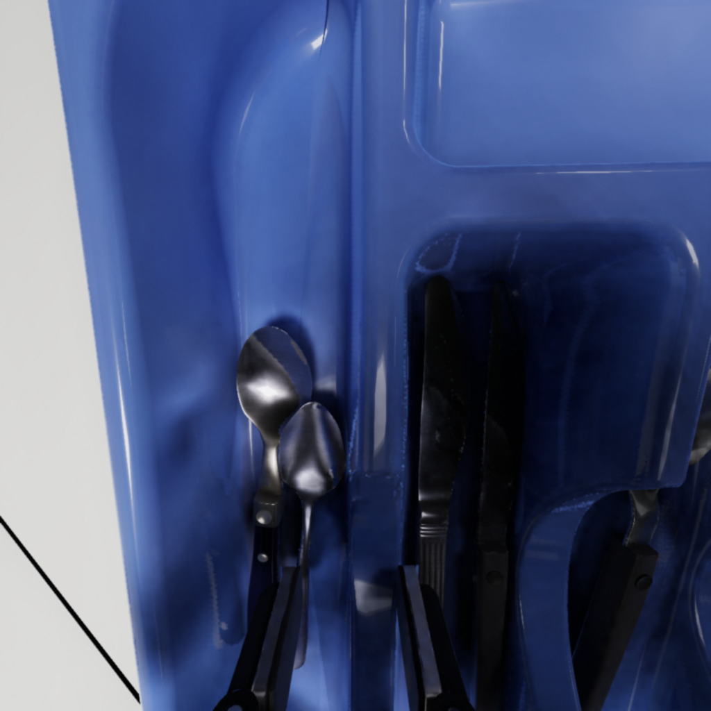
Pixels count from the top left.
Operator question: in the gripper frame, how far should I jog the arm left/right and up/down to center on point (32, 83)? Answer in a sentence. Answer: Move 0.121 m left and 0.195 m up.
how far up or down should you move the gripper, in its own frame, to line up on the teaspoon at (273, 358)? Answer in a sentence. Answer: It's 0.091 m up in the gripper's frame.
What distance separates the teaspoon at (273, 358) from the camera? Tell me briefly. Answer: Roughly 0.104 m from the viewpoint.
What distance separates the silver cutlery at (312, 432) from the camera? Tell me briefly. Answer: Roughly 0.108 m from the viewpoint.
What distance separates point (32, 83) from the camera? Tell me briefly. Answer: Roughly 0.103 m from the viewpoint.
